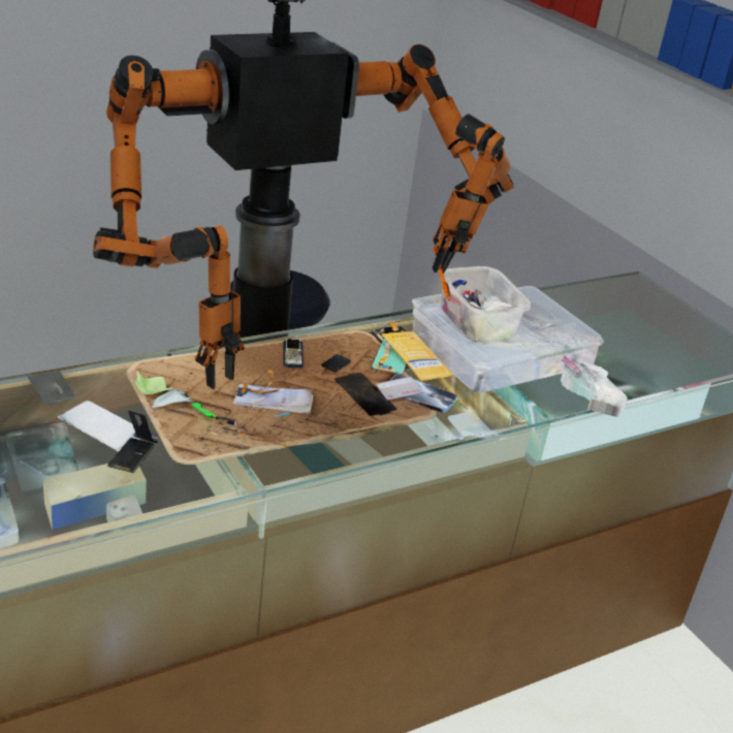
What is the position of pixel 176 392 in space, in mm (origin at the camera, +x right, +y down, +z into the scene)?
(-412, 57, 2319)

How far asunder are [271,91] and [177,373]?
68.5 centimetres

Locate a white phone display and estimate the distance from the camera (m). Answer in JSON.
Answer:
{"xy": [275, 395], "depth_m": 2.381}

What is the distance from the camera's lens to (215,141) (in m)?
2.614

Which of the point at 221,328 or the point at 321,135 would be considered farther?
the point at 321,135

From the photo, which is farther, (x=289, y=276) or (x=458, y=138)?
(x=289, y=276)

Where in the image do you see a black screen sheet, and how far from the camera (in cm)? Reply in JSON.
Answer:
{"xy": [351, 383], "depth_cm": 247.2}

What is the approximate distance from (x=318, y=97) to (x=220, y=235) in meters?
0.647

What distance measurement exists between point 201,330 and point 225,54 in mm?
714

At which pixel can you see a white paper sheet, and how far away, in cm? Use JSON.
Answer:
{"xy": [83, 417], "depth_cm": 224.7}

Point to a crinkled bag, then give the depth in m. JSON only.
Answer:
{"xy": [601, 402], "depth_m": 2.491}

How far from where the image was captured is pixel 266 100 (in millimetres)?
2486

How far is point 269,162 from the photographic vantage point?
2575 millimetres

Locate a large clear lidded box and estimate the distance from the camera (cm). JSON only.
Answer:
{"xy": [489, 378], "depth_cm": 250.4}

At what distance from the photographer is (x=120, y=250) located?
2.251 meters

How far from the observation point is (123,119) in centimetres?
240.4

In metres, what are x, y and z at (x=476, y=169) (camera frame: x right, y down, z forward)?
(0.240, -0.430, 2.347)

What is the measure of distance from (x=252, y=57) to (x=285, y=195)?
392 mm

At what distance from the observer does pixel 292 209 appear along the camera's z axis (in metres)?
2.726

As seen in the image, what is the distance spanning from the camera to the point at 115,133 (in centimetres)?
242.1

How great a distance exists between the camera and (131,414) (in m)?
2.136

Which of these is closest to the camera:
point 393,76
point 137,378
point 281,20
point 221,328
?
point 221,328
